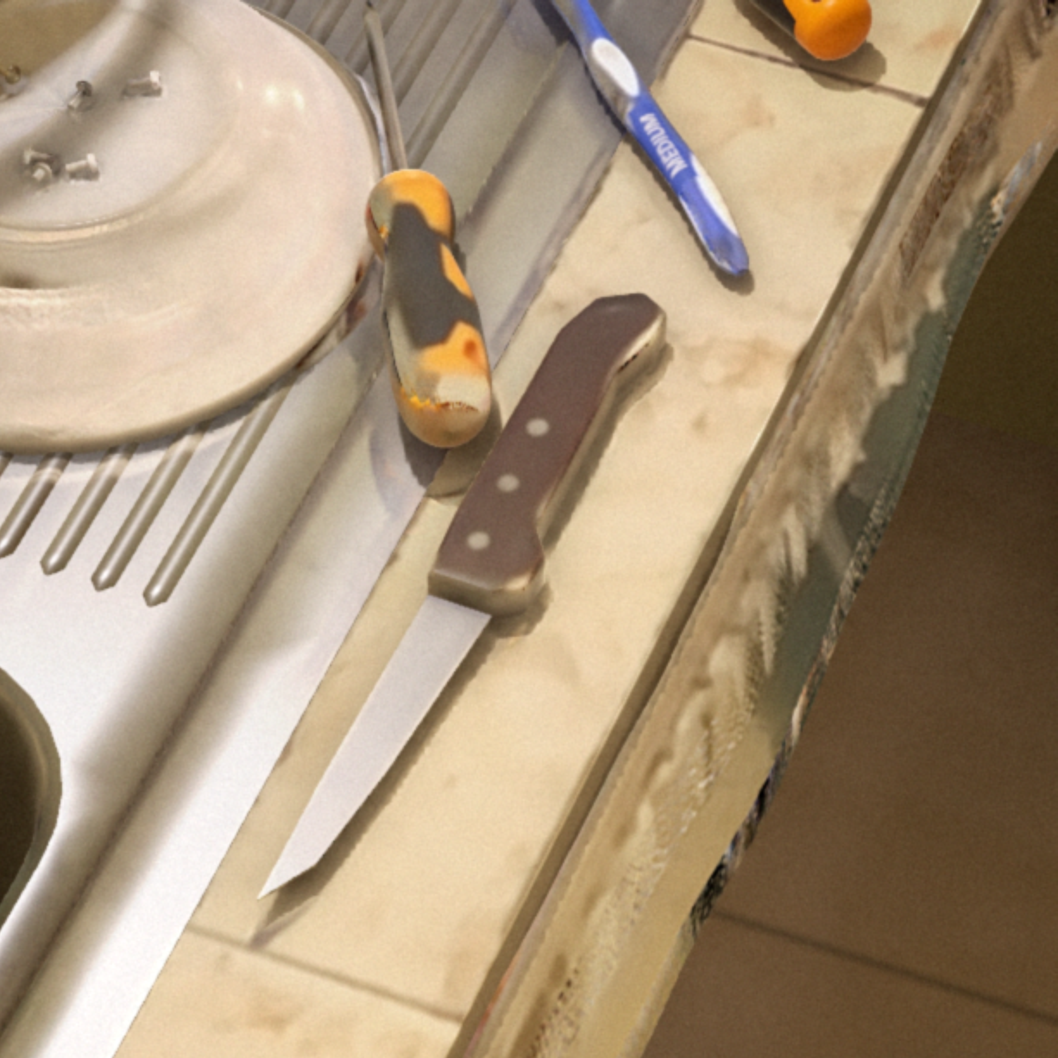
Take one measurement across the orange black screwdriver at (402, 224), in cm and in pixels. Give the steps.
Actual size ≈ 3.0 cm
Edges: (368, 232), (455, 214)
Size in the image = √((455 - 368)² + (232 - 214)²) = 89 px
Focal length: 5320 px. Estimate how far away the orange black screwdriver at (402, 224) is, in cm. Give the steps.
Distance = focal length × actual size / size in the image = 5320 × 3.0 / 89 = 179.3 cm
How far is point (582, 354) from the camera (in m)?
1.738
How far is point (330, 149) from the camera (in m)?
1.795
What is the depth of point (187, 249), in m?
1.747
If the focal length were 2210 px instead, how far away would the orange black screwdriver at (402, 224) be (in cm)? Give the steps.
Distance = focal length × actual size / size in the image = 2210 × 3.0 / 89 = 74.5 cm
